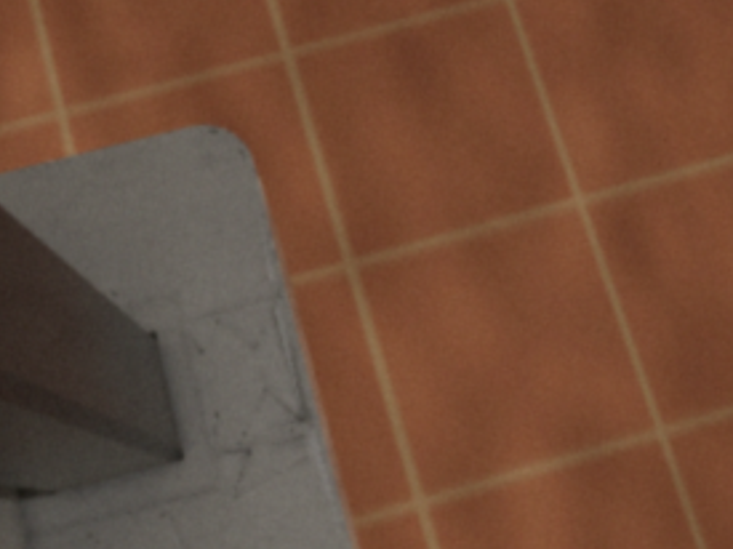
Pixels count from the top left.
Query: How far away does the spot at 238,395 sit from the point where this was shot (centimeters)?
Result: 77.0 cm
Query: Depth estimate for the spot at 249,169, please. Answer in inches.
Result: 32.9 in
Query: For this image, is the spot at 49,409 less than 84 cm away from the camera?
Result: yes
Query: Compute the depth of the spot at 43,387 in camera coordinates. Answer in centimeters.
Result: 46.0 cm
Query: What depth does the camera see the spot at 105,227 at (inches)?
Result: 32.3 in
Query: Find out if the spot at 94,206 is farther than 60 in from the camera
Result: no
